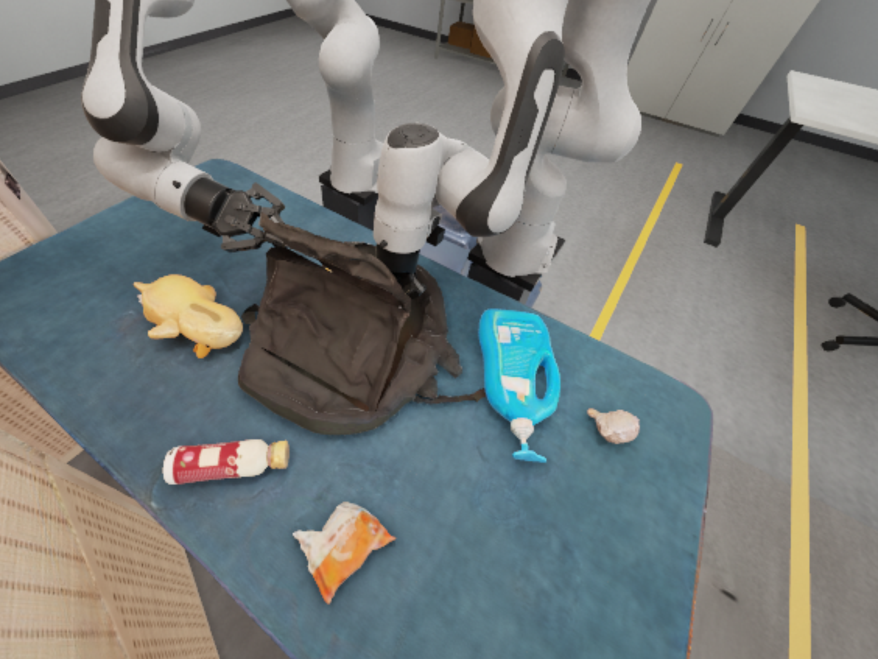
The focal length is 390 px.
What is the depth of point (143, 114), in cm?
55.4
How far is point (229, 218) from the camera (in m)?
0.647
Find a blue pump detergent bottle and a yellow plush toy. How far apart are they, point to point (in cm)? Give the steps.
Blue pump detergent bottle: at (511, 380), depth ≈ 67.9 cm
Yellow plush toy: at (189, 313), depth ≈ 70.1 cm
Difference in the image plane ≈ 58.5 cm
Depth difference = 70.1 - 67.9 = 2.2 cm
Straight-line distance = √(difference in the image plane² + depth difference²) = √(58.5² + 2.2²) = 58.5 cm
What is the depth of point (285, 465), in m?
0.593
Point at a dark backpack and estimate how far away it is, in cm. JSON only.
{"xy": [312, 371], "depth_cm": 71.0}
